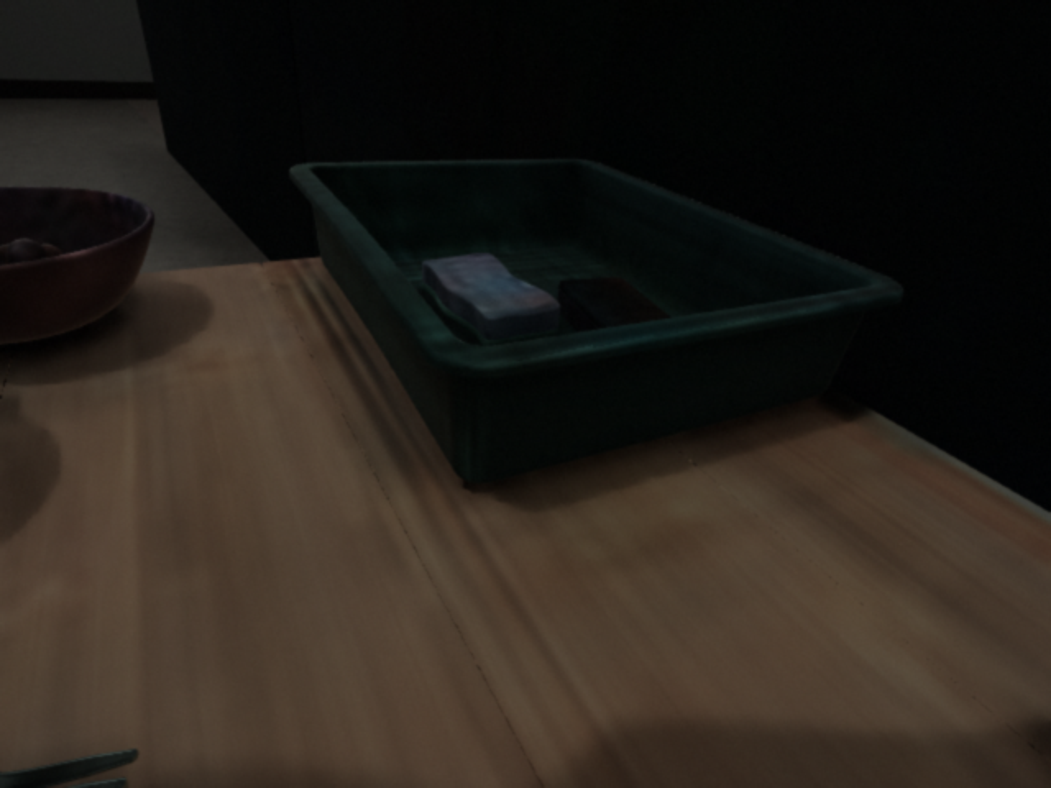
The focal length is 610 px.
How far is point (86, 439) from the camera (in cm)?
28.9
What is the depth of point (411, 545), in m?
0.25
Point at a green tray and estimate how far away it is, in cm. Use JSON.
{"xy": [550, 406], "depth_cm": 26.6}
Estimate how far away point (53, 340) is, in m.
0.36
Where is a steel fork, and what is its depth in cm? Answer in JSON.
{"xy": [122, 757], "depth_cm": 14.9}
